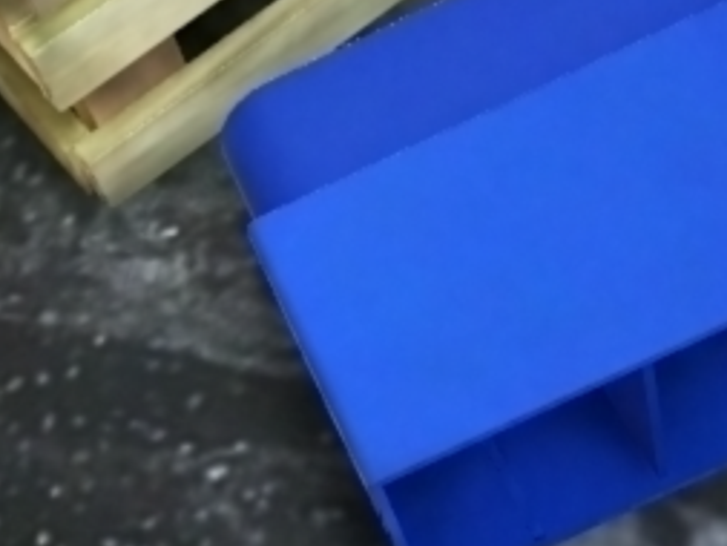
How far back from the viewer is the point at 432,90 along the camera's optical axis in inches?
7.86

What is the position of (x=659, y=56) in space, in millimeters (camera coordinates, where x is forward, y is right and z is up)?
(193, 33, 25)

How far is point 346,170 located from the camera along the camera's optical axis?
0.196 meters

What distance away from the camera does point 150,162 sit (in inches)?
9.30

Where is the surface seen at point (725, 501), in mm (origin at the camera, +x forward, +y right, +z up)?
(197, 41, -26)

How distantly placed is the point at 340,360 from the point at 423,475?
0.030m

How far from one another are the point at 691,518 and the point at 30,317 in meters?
0.094

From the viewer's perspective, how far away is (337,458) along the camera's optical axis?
21.0cm

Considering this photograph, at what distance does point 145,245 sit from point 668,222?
83mm

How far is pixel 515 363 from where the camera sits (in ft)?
0.575

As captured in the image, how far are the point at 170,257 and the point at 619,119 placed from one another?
0.072 meters

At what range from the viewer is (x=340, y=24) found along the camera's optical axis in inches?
9.58

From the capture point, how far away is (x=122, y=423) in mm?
219

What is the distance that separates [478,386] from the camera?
0.573ft

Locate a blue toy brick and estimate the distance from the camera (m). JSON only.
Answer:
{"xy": [579, 228], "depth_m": 0.183}
